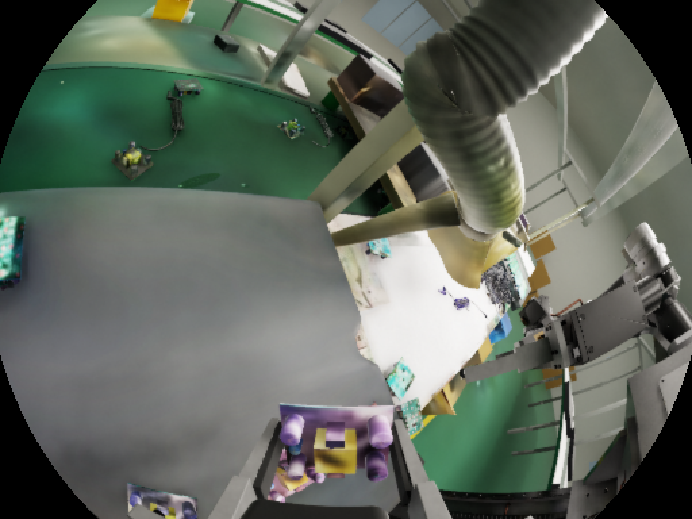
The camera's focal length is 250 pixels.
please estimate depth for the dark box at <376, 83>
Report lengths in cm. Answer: Maybe 47.3 cm.
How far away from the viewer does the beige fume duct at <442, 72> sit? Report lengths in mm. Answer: Close to 103 mm.
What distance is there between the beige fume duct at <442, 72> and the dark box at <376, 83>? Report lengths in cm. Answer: It's about 48.2 cm.
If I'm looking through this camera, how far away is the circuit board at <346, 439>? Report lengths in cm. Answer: About 8.9 cm from the camera.
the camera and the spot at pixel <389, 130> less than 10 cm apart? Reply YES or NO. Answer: NO
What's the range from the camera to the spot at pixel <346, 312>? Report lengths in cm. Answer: About 25.9 cm from the camera.
